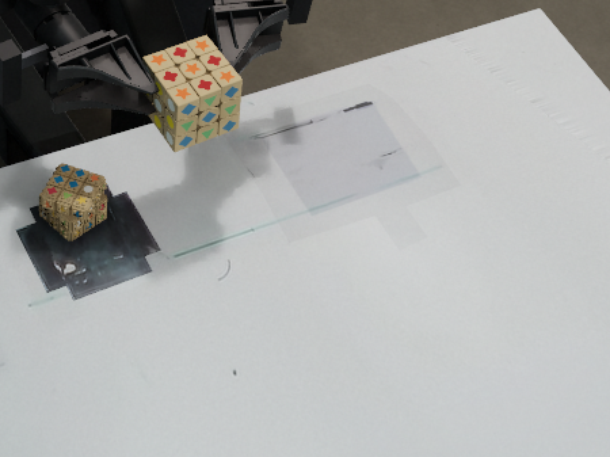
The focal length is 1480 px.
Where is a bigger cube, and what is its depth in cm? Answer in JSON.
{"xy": [187, 68], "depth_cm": 180.0}
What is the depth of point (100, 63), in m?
1.785
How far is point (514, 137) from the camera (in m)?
2.136
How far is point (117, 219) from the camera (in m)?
1.898
